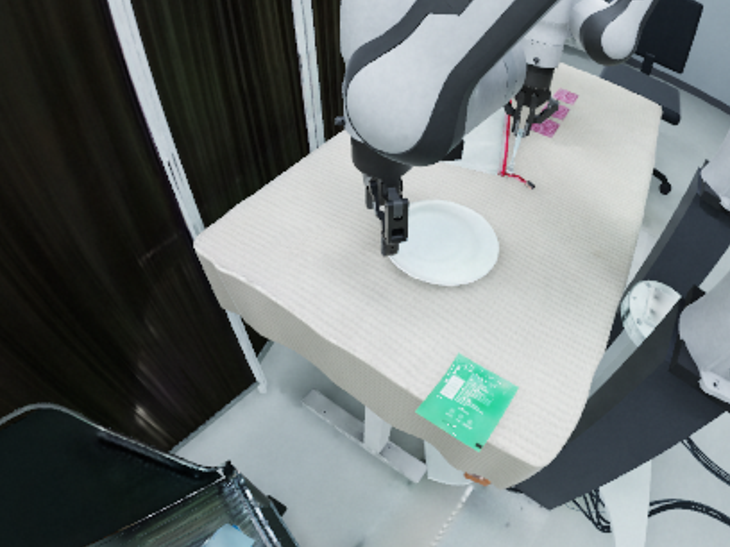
Depth estimate for the green packet at column 475, row 404, please. Tell me briefly.

The green packet at column 475, row 404 sits about 17.9 in away.

Point column 526, row 460 and point column 188, row 113: distance? Tell me briefly.

It's about 26.8 in.

What's the distance from my viewpoint to point column 362, row 149? Tell me briefly.

About 17.4 in from the camera.

How far is point column 373, row 361 to the trolley at column 22, row 487? Tell me briefly.

They're about 23.3 in apart.

What depth does the camera see point column 188, row 113 at? Tell me briefly.

Maybe 24.1 in.

Estimate, in the real 3D scene, the distance from the white plate at column 433, row 231 to the green packet at column 475, row 404. Tell me briefly.

10.8 in or so.

